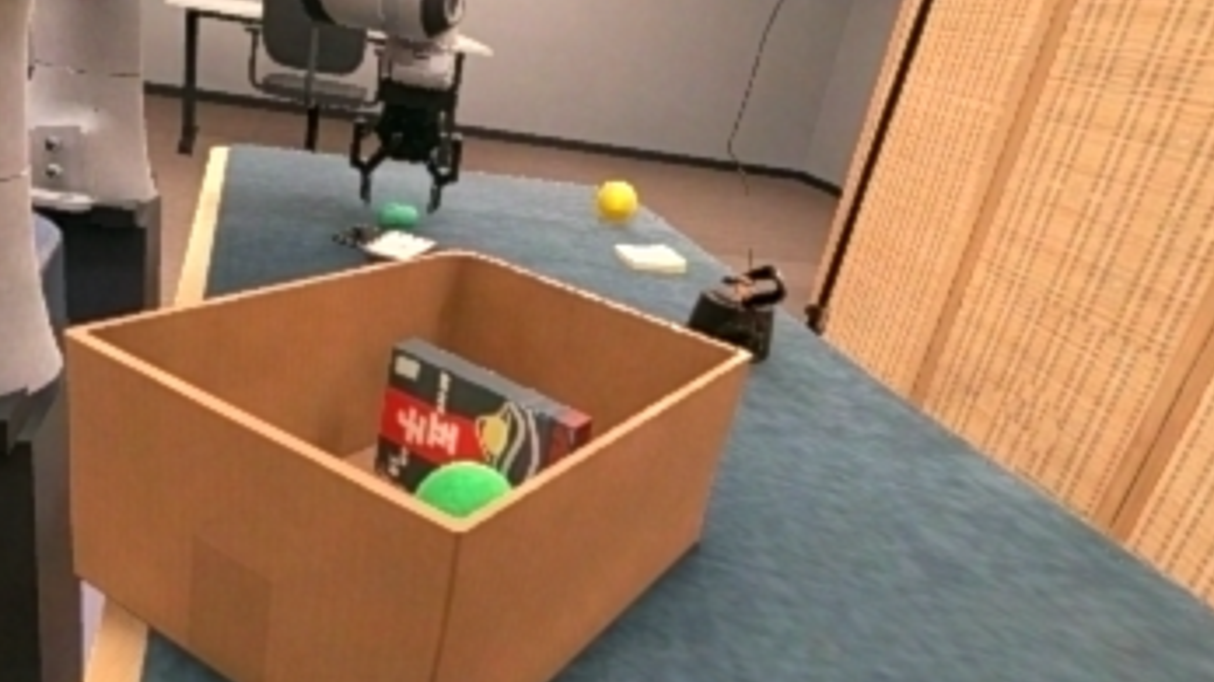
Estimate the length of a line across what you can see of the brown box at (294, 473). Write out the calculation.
Real size ~ 30.9 cm
Edge pixels: (66, 389), (636, 599)
Apparent size = sqrt((636 - 66)**2 + (599 - 389)**2) = 607 px
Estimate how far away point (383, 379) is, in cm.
61.9
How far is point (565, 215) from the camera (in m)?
1.425
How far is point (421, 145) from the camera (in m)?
1.138
